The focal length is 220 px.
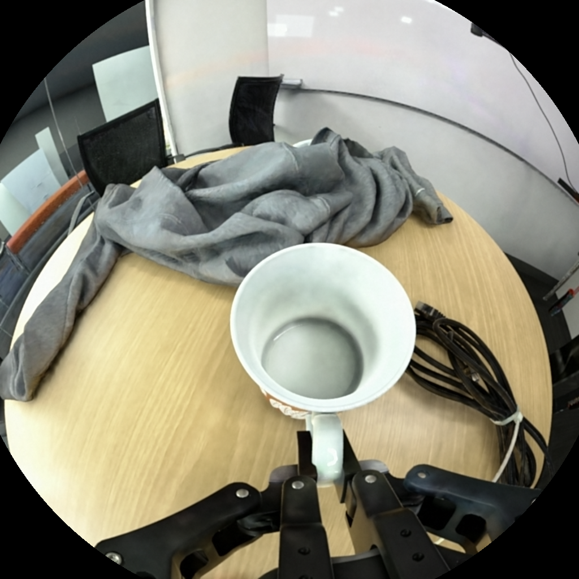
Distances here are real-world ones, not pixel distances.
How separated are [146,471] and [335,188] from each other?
35.0 cm

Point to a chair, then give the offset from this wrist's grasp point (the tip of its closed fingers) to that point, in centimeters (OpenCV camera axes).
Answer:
[255, 119], offset (-17.7, -88.2, 73.1)

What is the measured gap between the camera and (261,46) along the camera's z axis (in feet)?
2.380

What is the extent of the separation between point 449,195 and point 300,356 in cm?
160.6

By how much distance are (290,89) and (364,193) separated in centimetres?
127.8

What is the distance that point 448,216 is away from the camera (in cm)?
29.4

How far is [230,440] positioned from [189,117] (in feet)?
6.117

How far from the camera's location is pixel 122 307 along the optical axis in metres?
0.212

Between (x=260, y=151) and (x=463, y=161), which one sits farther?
(x=463, y=161)

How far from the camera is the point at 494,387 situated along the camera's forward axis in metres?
0.108

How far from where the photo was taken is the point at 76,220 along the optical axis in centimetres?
60.9

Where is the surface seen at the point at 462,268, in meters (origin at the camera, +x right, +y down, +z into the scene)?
(0.242, -0.030, 0.246)

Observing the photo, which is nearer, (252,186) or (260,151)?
(252,186)

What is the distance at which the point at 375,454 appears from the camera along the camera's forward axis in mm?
132

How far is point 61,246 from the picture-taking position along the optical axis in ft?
0.974

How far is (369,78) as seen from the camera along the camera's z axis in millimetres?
759

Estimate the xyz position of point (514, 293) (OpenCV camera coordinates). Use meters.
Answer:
(0.349, 0.007, 0.219)

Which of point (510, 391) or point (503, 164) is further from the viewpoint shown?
point (503, 164)

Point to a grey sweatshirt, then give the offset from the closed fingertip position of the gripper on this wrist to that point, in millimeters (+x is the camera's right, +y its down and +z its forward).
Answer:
[219,245], offset (-77, -121, 86)
